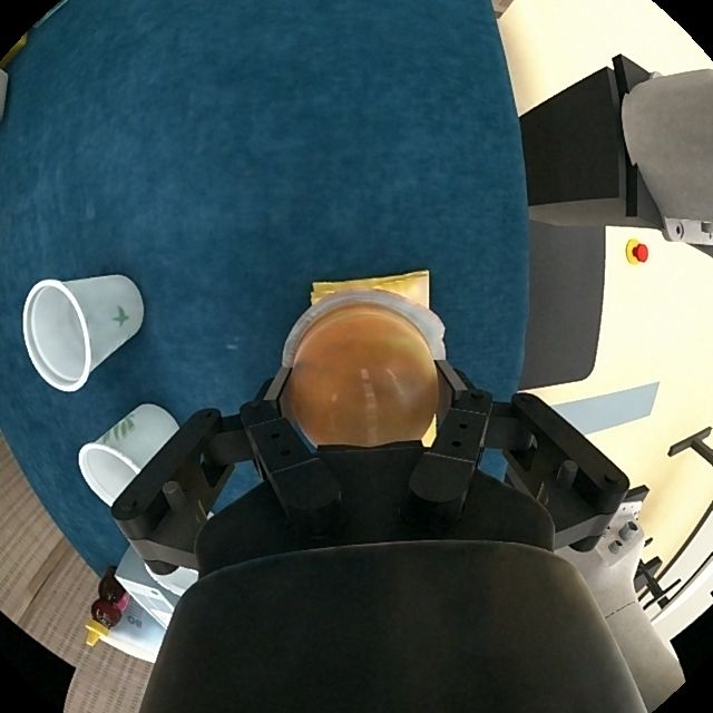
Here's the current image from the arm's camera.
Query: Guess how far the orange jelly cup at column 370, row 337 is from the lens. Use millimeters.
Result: 125 millimeters
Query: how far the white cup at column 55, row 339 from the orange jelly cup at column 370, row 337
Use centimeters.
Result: 22.7 centimeters
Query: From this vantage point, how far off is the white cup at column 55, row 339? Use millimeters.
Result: 158 millimeters
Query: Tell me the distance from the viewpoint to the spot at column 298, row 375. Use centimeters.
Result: 13.2 centimeters
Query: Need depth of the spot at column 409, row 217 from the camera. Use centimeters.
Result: 19.5 centimeters
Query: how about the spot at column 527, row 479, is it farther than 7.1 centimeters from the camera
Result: yes
